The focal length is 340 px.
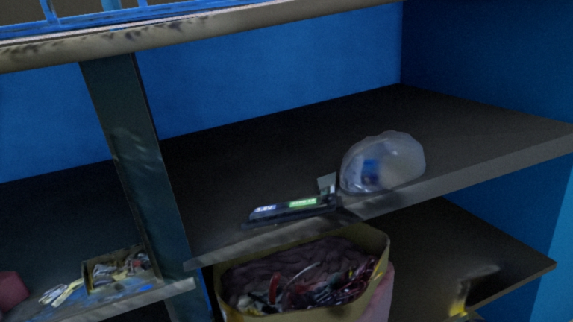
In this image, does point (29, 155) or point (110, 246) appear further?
point (29, 155)

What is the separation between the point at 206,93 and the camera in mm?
1011

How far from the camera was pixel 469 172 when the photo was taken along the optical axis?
62.3cm

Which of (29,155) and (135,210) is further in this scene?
(29,155)

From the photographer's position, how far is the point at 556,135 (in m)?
0.700

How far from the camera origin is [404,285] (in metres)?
0.842

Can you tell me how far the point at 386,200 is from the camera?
0.570 m

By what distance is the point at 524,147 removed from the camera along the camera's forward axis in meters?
0.666

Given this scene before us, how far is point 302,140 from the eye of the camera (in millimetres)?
843

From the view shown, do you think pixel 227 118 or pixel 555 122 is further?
pixel 227 118

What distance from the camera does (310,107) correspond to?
43.05 inches

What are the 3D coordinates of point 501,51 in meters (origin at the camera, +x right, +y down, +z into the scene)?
(0.540, -0.276, 0.854)

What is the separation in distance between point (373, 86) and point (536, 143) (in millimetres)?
620

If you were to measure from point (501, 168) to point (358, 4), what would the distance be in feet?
1.491

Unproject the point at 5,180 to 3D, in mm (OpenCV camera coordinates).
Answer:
(-741, 52, 899)

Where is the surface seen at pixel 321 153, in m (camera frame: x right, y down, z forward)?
(0.079, -0.017, 0.759)

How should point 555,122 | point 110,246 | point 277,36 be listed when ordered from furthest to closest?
point 277,36
point 555,122
point 110,246

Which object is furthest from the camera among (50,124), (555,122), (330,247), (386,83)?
(386,83)

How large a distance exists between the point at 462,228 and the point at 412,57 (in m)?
0.572

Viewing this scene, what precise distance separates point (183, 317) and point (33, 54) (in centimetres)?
40.0

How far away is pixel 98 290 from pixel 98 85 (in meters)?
0.288

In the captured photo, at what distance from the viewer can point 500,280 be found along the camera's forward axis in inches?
32.43

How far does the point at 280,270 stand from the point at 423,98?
0.712 m
